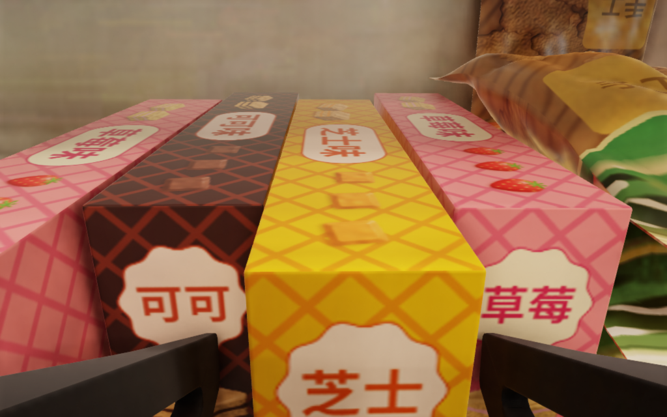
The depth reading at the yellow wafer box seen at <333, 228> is 3.6 inches.
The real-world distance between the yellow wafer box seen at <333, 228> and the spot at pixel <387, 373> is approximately 1.1 inches.
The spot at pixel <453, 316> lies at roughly 3.1 inches from the camera.
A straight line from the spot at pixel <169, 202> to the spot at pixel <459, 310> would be 2.6 inches long.
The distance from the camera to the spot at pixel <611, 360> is 2.9 inches.
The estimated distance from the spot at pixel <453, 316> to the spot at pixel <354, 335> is 0.7 inches.
